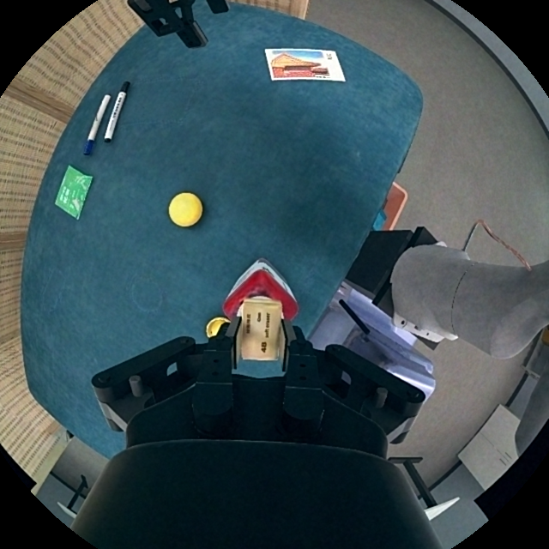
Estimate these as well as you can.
Q1. What's the camera-distance offset of the yellow ball at (x=187, y=215) beyond the cream eraser block at (x=261, y=340)? Answer in a sentence.
A1. The offset in depth of the yellow ball at (x=187, y=215) relative to the cream eraser block at (x=261, y=340) is 14.2 cm.

Q2. Distance of the green square packet at (x=74, y=192) from the lens? Answer in a sentence.
A2. The camera's distance to the green square packet at (x=74, y=192) comes out to 30.5 cm.

Q3. Of the rectangular picture card at (x=312, y=59) and the point at (x=377, y=240), which sits deeper in the scene? Answer in a sentence.
A3. Between the rectangular picture card at (x=312, y=59) and the point at (x=377, y=240), the one lying at greater depth is the point at (x=377, y=240).

Q4. How far off is the white marker at (x=111, y=121) from whoever took this picture? Answer in a sentence.
A4. The z-distance from the camera to the white marker at (x=111, y=121) is 28.0 cm.

Q5. what depth is the point at (x=305, y=486) at
Answer in a sentence.
A5. The camera is separated from the point at (x=305, y=486) by 1.9 cm.

Q6. Which object lies further away from the lens, the point at (x=147, y=155) or the point at (x=363, y=284)? Answer in a sentence.
A6. For the point at (x=147, y=155) versus the point at (x=363, y=284), the deeper object is the point at (x=363, y=284).

Q7. So how far away from us is the point at (x=269, y=102) in this picture? Answer in a sentence.
A7. The picture puts the point at (x=269, y=102) at a depth of 30.8 cm.

